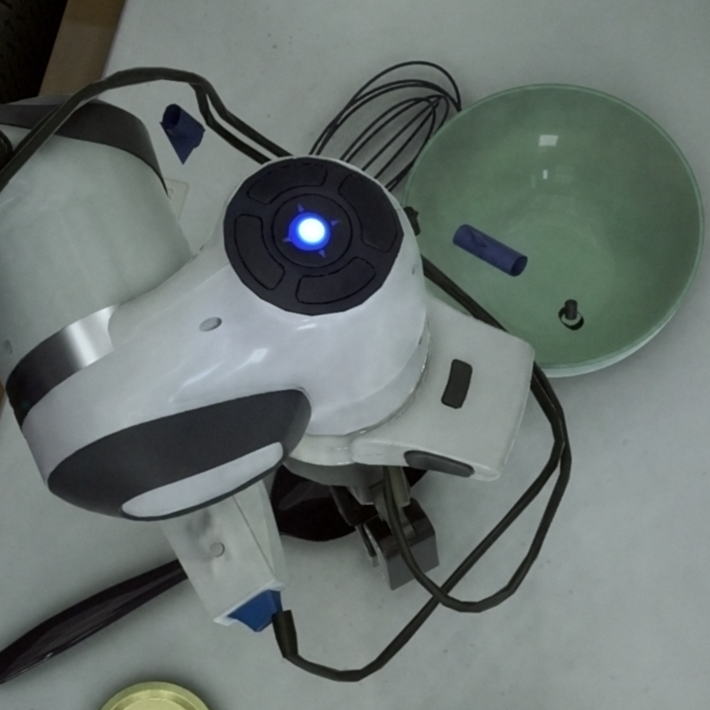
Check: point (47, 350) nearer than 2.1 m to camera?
yes
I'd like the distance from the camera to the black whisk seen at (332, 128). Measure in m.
~1.49 m
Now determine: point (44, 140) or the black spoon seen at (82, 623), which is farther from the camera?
the black spoon seen at (82, 623)
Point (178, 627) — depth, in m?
~1.46 m
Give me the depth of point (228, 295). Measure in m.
~1.15 m
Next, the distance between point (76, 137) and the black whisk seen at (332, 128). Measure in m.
~0.30 m
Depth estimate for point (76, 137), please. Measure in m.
~1.20 m
